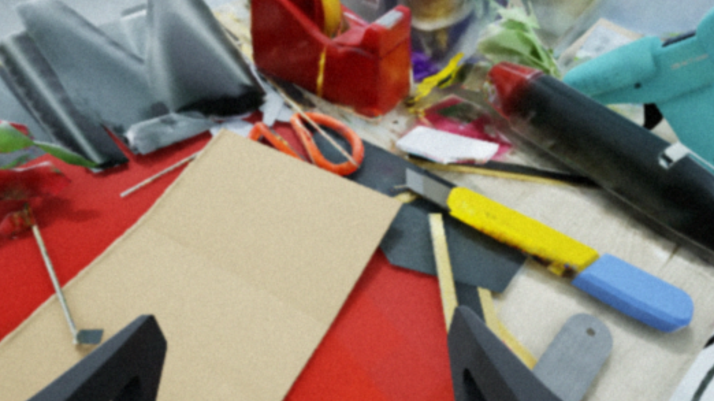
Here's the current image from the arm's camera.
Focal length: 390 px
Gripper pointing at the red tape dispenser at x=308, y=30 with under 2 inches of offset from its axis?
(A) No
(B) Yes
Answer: B
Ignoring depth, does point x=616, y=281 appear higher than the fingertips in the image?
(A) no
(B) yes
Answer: B
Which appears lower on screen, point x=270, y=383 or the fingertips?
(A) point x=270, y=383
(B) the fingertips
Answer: A
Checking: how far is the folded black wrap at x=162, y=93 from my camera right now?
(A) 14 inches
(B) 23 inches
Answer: A
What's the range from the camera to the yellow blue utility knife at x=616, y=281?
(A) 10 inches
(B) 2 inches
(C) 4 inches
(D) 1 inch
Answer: A
